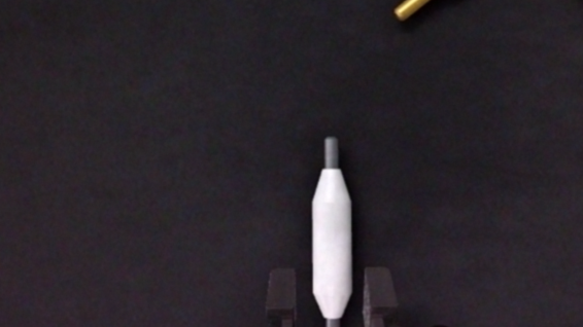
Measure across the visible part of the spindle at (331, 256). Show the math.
Real size: about 1.2 cm
Endpoints: (313, 256), (350, 256)
Apparent size = 350 - 313 = 37 px
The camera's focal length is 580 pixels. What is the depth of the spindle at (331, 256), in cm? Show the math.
Distance = focal length * real size / apparent size = 580 * 1.2 / 37 = 18.8 cm
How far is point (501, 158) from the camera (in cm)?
20.6
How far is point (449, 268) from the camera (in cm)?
20.3
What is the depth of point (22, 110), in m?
0.205
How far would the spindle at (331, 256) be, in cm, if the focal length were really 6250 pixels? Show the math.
Distance = focal length * real size / apparent size = 6250 * 1.2 / 37 = 202.7 cm
